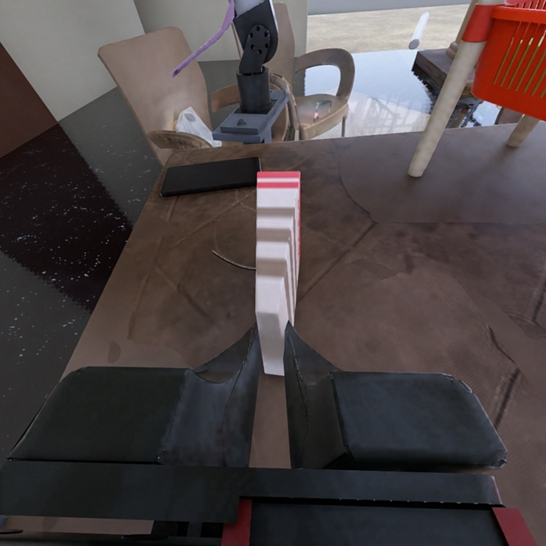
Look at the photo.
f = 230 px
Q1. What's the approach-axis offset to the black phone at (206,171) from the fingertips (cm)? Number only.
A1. 27.7

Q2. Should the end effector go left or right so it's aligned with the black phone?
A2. left

